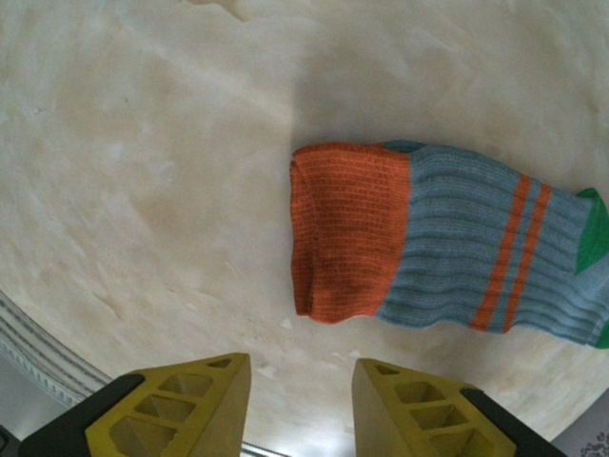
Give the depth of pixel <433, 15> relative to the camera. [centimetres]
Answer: 10.4 cm
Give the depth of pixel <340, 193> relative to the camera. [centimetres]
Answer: 12.2 cm
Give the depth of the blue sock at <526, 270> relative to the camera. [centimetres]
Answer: 13.5 cm
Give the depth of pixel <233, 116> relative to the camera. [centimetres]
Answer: 12.3 cm
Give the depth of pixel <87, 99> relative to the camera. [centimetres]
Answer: 11.8 cm
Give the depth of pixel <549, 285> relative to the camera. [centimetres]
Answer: 14.1 cm
